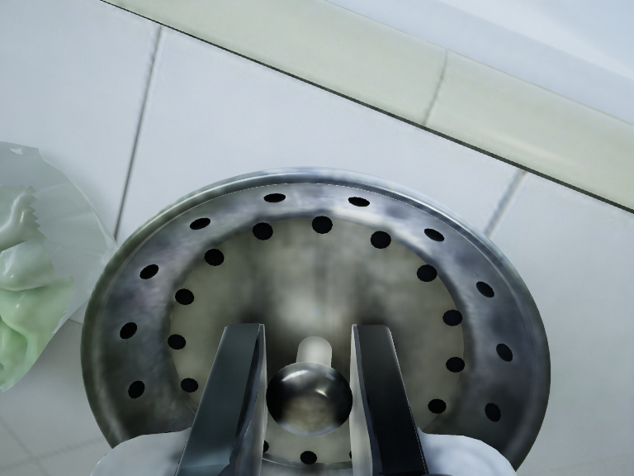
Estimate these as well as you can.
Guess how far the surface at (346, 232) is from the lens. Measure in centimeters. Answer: Around 9.5 cm.
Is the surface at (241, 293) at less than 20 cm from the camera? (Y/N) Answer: Y
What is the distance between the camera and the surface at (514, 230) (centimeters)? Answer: It's 16.8 cm away.
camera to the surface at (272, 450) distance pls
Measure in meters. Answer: Roughly 0.117 m.
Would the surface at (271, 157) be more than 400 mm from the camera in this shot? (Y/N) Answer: N
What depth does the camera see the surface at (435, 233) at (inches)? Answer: The surface at (435, 233) sits about 3.4 in away.
